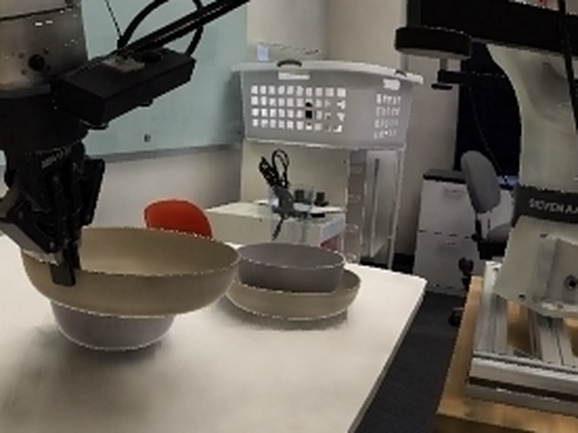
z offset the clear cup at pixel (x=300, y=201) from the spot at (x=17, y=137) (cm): 79.8
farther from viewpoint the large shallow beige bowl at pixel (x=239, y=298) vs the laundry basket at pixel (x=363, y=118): laundry basket
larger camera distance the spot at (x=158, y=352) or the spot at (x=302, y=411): spot at (x=158, y=352)
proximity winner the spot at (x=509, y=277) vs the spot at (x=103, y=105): spot at (x=103, y=105)
